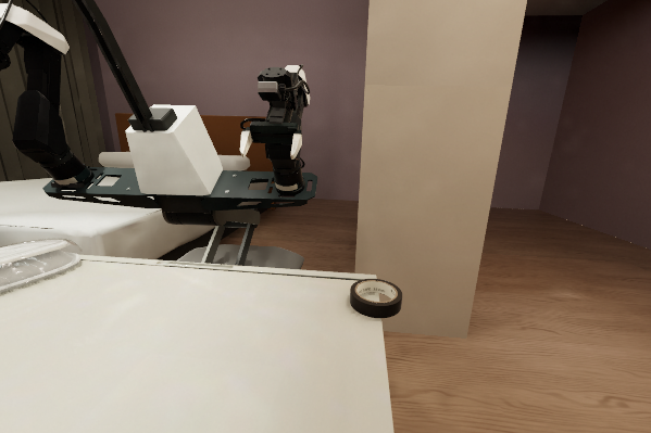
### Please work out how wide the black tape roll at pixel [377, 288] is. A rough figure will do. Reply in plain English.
Looks like 6 cm.

